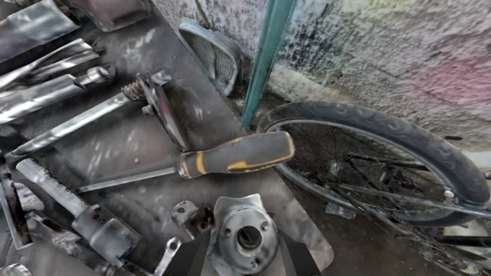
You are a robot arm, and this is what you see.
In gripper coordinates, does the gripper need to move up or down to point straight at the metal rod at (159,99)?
up

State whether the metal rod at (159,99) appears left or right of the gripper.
left

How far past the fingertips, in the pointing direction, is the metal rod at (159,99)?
2.0 centimeters

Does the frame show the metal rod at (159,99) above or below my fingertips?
above

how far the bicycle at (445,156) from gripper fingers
43.0 centimeters

